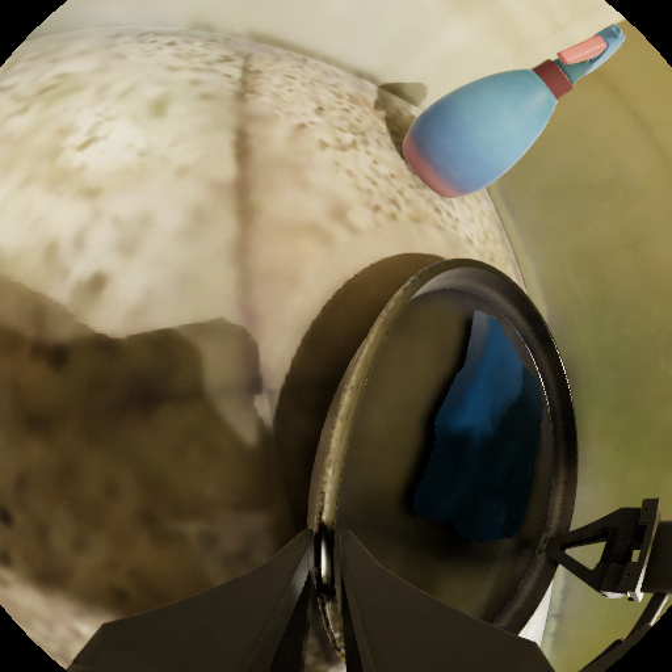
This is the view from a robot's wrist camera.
Prompt: Find the depth of the blue cloth near (500, 420). Answer in cm. Return JSON.
Response: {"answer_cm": 16.0}

Prompt: What's the camera's distance to pixel (46, 410) in cm? Return JSON.
Response: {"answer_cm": 6.3}

Prompt: how about the light blue spray bottle near (481, 130), is it farther than 7 centimeters from the camera
Return JSON.
Response: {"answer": true}

Prompt: In the actual world, the light blue spray bottle near (481, 130) is how far from the blue cloth near (500, 420) in cm? Return JSON.
Response: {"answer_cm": 19.4}

